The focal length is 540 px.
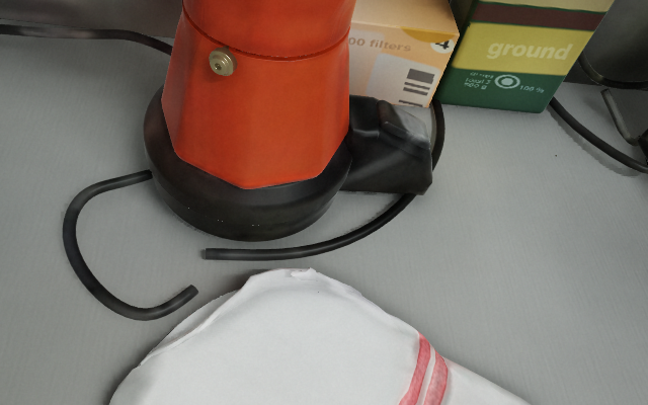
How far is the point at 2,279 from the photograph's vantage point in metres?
0.273

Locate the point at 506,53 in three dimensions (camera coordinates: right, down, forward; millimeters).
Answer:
(129, -106, 381)

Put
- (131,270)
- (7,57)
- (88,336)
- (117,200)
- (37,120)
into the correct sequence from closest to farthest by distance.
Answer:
(88,336)
(131,270)
(117,200)
(37,120)
(7,57)

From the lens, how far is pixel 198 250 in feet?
0.996

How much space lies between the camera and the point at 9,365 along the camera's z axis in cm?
24.9

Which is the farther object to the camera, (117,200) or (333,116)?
(117,200)

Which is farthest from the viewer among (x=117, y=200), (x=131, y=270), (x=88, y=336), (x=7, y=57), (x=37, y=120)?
(x=7, y=57)

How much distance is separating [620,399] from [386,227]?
15.9 cm

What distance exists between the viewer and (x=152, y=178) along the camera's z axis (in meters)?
0.325

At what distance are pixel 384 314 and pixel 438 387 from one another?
45 millimetres

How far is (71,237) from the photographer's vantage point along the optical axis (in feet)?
0.936

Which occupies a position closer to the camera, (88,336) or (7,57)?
(88,336)

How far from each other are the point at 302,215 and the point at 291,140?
53 millimetres

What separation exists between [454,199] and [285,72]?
0.175 m

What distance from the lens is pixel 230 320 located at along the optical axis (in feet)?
0.889

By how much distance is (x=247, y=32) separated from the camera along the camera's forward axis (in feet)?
0.710

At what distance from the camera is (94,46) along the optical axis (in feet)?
1.284

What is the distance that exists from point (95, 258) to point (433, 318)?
189mm

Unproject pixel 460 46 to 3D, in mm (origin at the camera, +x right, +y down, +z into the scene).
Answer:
(95, -109, 375)

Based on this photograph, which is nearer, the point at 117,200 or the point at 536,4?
the point at 117,200

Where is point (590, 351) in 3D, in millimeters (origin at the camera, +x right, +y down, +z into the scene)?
(153, 86, 308)

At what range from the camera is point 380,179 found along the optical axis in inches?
13.14

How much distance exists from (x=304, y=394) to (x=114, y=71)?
0.263 m
